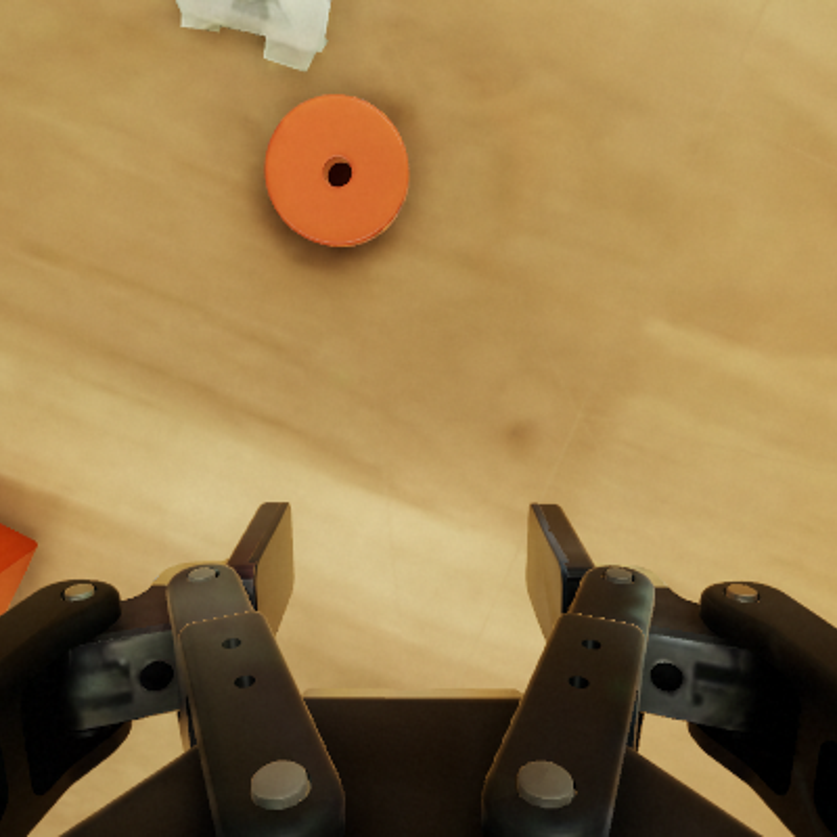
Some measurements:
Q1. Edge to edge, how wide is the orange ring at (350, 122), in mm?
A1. ~37 mm

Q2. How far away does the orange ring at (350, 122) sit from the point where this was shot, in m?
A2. ~0.179 m

